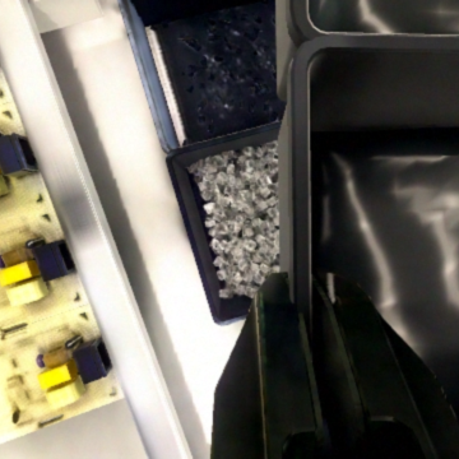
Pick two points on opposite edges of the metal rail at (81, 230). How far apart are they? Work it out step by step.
Physical size: about 2.6 cm
Opposite edges: (65, 236), (106, 221)
Size in pixels = sqrt((106 - 65)^2 + (236 - 221)^2) = 44 px
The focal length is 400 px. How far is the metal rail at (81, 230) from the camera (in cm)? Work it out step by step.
Depth = focal length * physical size / size in pixels = 400 * 2.6 / 44 = 23.6 cm
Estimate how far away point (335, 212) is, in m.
0.120
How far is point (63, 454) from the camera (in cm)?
31.5
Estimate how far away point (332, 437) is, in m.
0.078
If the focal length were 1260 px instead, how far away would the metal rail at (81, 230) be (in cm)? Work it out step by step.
Depth = focal length * physical size / size in pixels = 1260 * 2.6 / 44 = 74.5 cm
